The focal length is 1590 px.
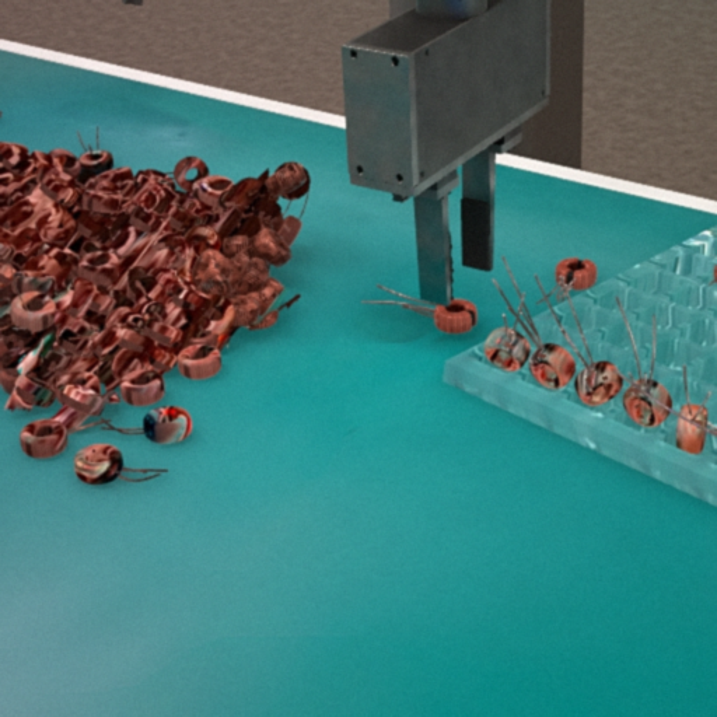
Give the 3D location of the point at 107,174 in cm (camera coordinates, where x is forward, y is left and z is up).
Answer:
(117.3, 18.5, 13.6)

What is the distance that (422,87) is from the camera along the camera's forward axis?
2.851 ft

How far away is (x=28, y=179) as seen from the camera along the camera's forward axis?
1.12m

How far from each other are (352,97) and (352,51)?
0.088 ft

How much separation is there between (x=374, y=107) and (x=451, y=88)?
0.163ft

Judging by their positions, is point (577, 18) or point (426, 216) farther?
point (577, 18)

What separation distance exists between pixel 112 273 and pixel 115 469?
0.19 meters

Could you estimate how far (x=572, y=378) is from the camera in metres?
0.94

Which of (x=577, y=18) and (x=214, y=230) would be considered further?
(x=577, y=18)

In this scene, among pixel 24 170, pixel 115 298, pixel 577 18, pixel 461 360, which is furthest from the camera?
pixel 577 18

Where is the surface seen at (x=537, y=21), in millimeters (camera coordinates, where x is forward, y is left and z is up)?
(965, -108, 204)

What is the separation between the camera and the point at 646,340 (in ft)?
3.20

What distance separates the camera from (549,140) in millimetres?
1583

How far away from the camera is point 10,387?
968 millimetres

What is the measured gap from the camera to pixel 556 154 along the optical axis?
1.60 metres

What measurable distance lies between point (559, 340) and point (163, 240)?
0.27 m

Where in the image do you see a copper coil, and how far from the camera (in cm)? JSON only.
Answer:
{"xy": [451, 319], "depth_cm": 100.6}

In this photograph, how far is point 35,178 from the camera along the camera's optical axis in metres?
1.12

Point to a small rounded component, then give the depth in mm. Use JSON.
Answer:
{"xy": [101, 464], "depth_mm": 878}
